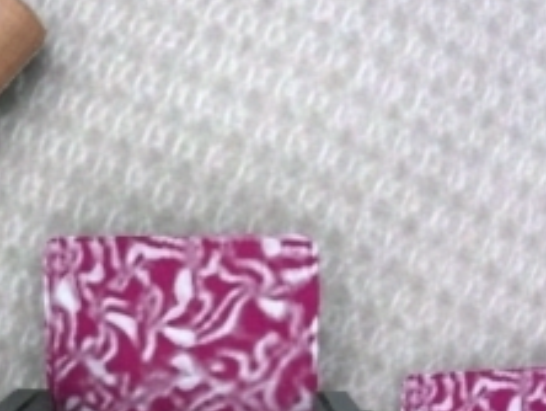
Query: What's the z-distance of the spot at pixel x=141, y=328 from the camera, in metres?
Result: Maybe 0.132m.
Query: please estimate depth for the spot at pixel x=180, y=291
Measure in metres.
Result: It's about 0.132m away.
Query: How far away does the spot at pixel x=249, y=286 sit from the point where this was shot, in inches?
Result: The spot at pixel x=249, y=286 sits about 5.2in away.
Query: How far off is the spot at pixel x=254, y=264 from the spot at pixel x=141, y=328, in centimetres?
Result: About 2.7cm.
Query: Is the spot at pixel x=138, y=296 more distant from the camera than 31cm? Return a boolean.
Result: False
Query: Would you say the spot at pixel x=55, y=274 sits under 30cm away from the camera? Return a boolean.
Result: True
